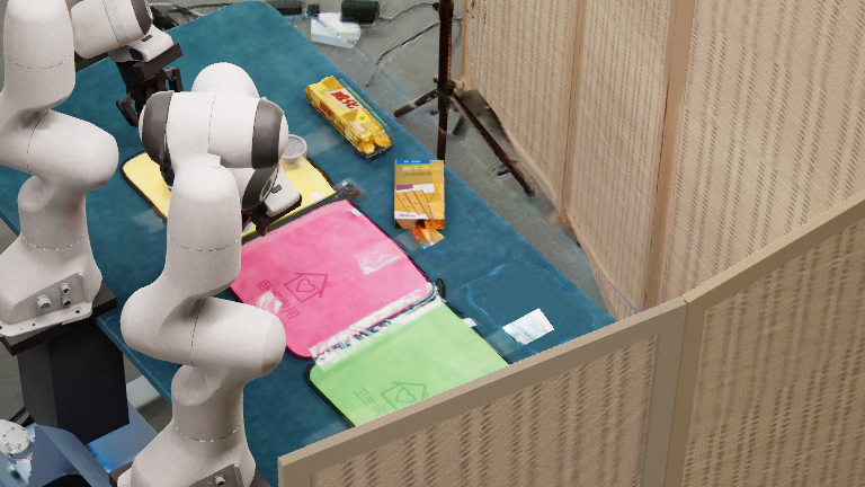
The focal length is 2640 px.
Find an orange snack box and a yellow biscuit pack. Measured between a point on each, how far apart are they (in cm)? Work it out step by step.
Orange snack box: at (424, 187), depth ≈ 471.8 cm
Yellow biscuit pack: at (366, 124), depth ≈ 481.0 cm
Difference in the image plane ≈ 15.7 cm
Depth difference = 481.0 - 471.8 = 9.2 cm
Total distance = √(difference in the image plane² + depth difference²) = √(15.7² + 9.2²) = 18.2 cm
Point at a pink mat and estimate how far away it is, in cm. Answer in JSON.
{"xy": [330, 245], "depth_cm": 464.6}
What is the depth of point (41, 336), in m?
4.466
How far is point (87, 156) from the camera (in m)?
4.236
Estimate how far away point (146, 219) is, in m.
4.686
